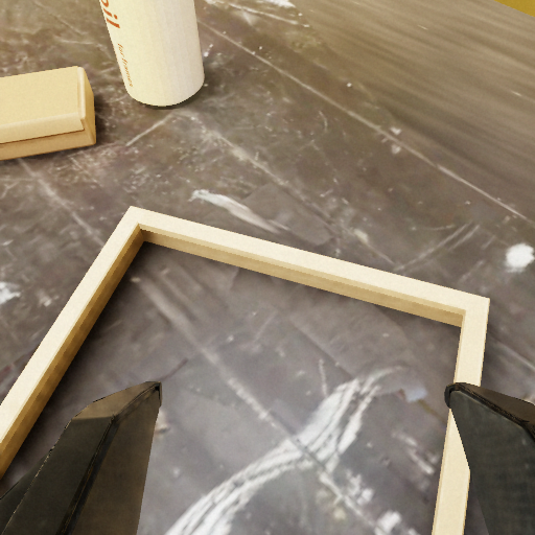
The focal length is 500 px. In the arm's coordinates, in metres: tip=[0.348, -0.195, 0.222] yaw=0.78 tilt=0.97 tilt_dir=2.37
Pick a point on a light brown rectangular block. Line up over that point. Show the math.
Light brown rectangular block: pixel (30, 116)
Going straight down, the gripper lands at: (292, 510)
Offset right in the image: about -0.173 m
Offset up in the image: about 0.237 m
Image right, in the arm's axes = (cos(yaw), sin(yaw)) = (cos(0.78), sin(0.78)) = (0.711, 0.703)
Image up, in the arm's axes = (-sin(yaw), cos(yaw)) = (-0.703, 0.711)
Move = offset right * image right + offset up * image up = -0.173 * (0.711, 0.703) + 0.237 * (-0.703, 0.711) = (-0.290, 0.047) m
New position = tip + move = (0.348, -0.195) + (-0.290, 0.047) = (0.058, -0.148) m
Distance to move = sqrt((-0.290)^2 + 0.047^2) = 0.294 m
Already lined up (within 0.02 m)? 0.294 >= 0.02, so no
